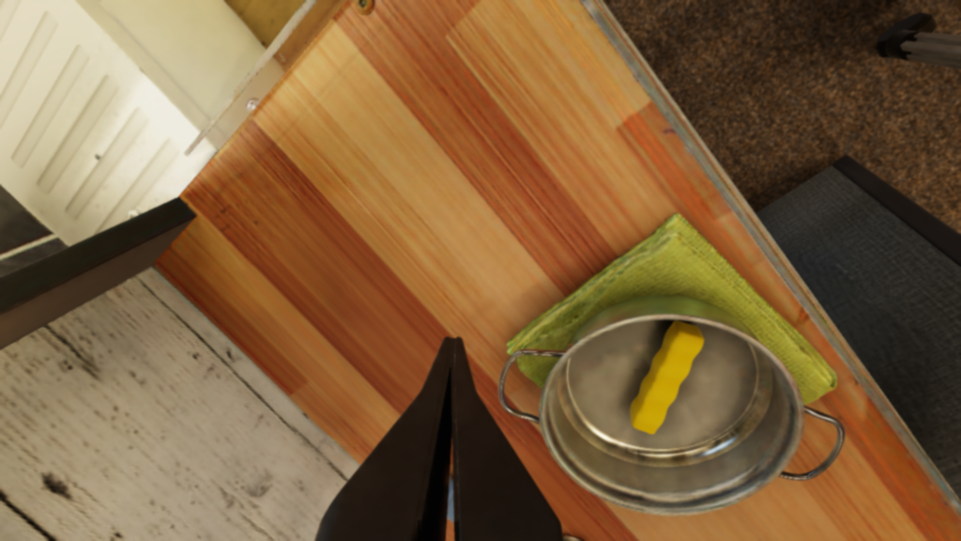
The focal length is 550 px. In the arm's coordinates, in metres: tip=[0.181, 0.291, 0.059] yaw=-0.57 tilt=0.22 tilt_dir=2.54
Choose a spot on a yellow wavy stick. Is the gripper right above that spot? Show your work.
Yellow wavy stick: pixel (684, 342)
Going straight down, the gripper lands at: (498, 259)
Error right in the picture ≈ 0.079 m
Error up in the picture ≈ -0.017 m
Picture right, in the arm's axes = (cos(yaw), sin(yaw)) = (cos(-0.57), sin(-0.57)) = (0.842, -0.540)
Picture up, in the arm's axes = (-sin(yaw), cos(yaw)) = (0.540, 0.842)
Move = error right · picture right + error up · picture up = 0.079 · (0.842, -0.540) + (-0.017) · (0.540, 0.842) = (0.057, -0.057) m
New position = tip + move = (0.181, 0.291) + (0.057, -0.057) = (0.238, 0.234) m
Length of the move = √(0.057² + (-0.057)²) = 0.081 m
Lined up (within 0.02 m)? 0.081 ≥ 0.02, so no
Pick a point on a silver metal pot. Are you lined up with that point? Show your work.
Silver metal pot: pixel (751, 417)
Going straight down, the gripper lands at: (498, 259)
Error right in the picture ≈ 0.115 m
Error up in the picture ≈ -0.058 m
Picture right, in the arm's axes = (cos(yaw), sin(yaw)) = (cos(-0.57), sin(-0.57)) = (0.842, -0.540)
Picture up, in the arm's axes = (-sin(yaw), cos(yaw)) = (0.540, 0.842)
Move = error right · picture right + error up · picture up = 0.115 · (0.842, -0.540) + (-0.058) · (0.540, 0.842) = (0.066, -0.111) m
New position = tip + move = (0.181, 0.291) + (0.066, -0.111) = (0.247, 0.180) m
Length of the move = √(0.066² + (-0.111)²) = 0.129 m
Lined up (within 0.02 m)? 0.129 ≥ 0.02, so no
